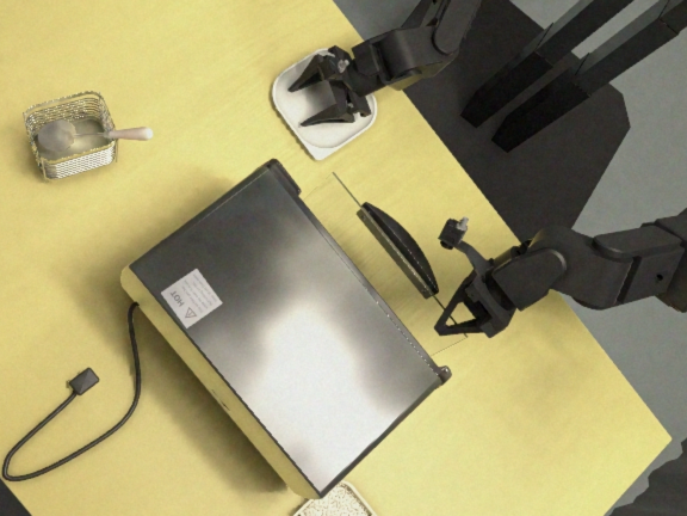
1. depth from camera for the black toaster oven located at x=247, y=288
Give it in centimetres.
Around 98.9 cm
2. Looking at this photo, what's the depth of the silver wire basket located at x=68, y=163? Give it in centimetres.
Around 108.4 cm
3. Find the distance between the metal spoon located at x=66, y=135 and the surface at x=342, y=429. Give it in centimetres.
Around 53.7 cm
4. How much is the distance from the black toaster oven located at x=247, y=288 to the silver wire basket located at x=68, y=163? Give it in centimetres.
Around 30.6 cm
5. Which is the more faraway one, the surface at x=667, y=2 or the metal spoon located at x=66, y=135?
The surface at x=667, y=2
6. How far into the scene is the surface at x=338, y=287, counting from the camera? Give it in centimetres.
Around 102.1 cm
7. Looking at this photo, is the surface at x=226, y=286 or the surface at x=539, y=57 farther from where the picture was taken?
The surface at x=539, y=57
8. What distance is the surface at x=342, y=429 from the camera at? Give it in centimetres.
Around 98.8 cm
